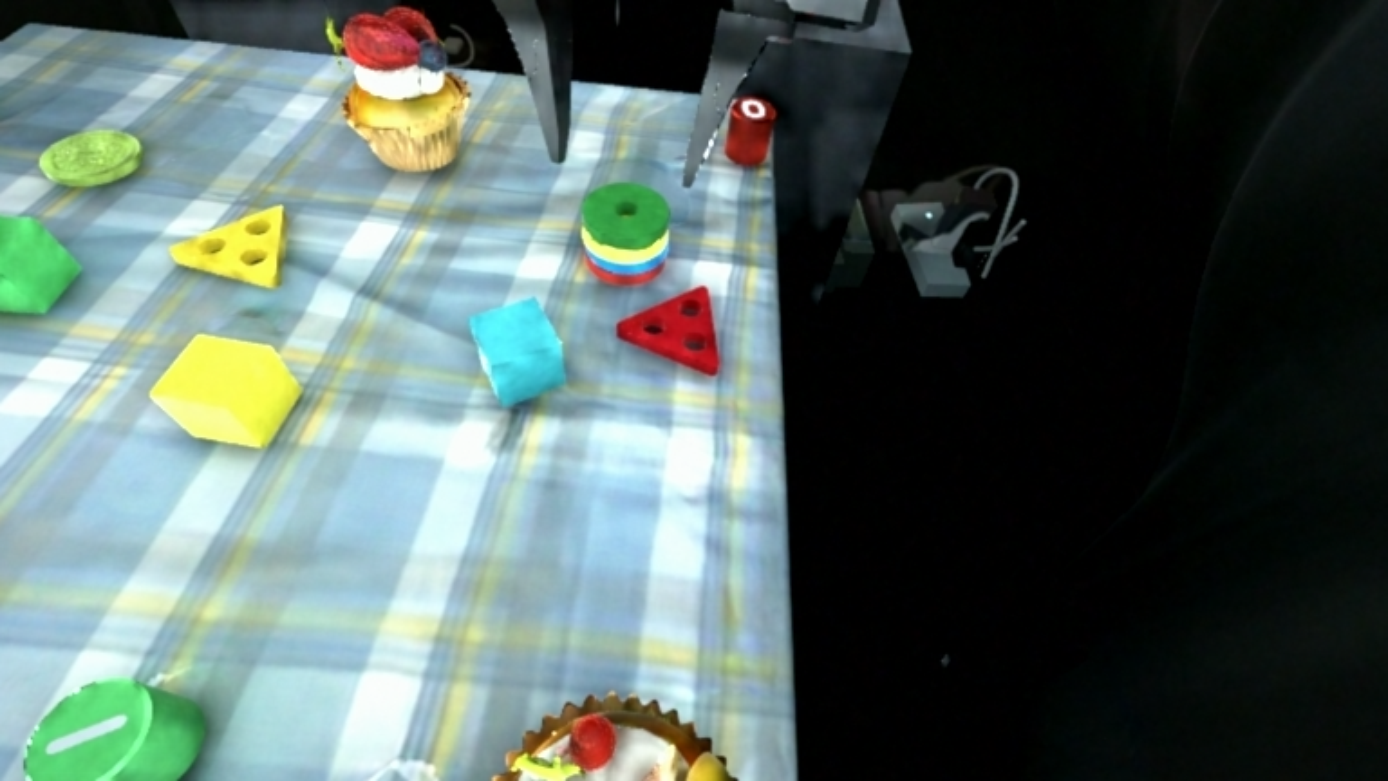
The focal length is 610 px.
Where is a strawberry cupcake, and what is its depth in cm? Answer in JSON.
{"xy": [431, 107], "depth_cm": 33.0}
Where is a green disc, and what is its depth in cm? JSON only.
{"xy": [600, 219], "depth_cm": 30.0}
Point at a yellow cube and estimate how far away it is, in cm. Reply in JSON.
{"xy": [232, 407], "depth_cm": 22.4}
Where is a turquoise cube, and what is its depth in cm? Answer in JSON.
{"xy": [503, 342], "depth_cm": 25.2}
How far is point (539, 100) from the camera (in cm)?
26.5
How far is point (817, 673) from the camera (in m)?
0.926
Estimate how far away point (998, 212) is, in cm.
166.9
